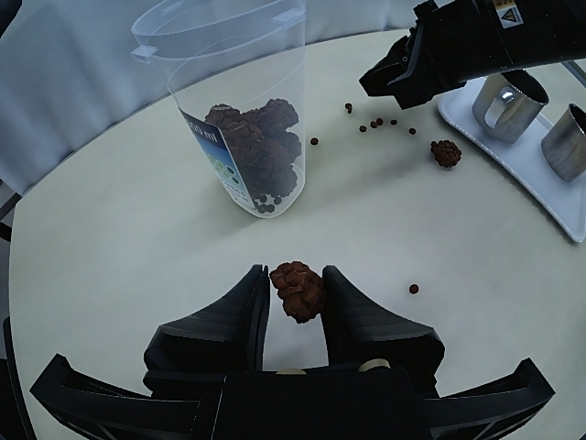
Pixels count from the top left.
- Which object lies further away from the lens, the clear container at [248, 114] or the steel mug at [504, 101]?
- the steel mug
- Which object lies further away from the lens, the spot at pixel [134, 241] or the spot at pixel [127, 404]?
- the spot at pixel [134, 241]
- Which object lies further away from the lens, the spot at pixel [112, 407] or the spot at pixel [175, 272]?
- the spot at pixel [175, 272]
